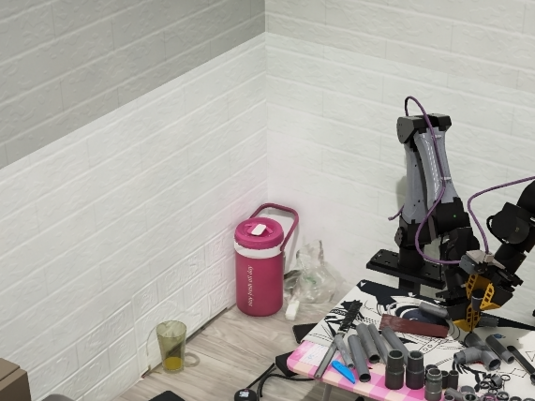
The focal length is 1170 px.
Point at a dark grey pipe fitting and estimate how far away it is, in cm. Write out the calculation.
Pixel: (415, 366)
Endpoints: (415, 350), (415, 389)
Apparent span = 389 − 350 = 39 px
Physical span ≈ 8.5 cm
Depth = focal length × physical span / apparent span = 1170 × 8.5 / 39 = 255.0 cm
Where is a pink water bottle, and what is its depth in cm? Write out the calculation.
Pixel: (255, 293)
Endpoints: (235, 254), (283, 263)
Apparent span = √((283 − 235)² + (263 − 254)²) = 49 px
Physical span ≈ 13.5 cm
Depth = focal length × physical span / apparent span = 1170 × 13.5 / 49 = 322.3 cm
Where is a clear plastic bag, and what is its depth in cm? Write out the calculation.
Pixel: (308, 288)
Endpoints: (308, 243), (310, 303)
Apparent span = √((310 − 308)² + (303 − 243)²) = 60 px
Physical span ≈ 16.9 cm
Depth = focal length × physical span / apparent span = 1170 × 16.9 / 60 = 329.6 cm
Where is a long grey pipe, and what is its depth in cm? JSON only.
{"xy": [370, 344], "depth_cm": 260.6}
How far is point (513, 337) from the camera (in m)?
2.677
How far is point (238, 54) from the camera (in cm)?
298.1
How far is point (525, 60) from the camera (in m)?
2.683
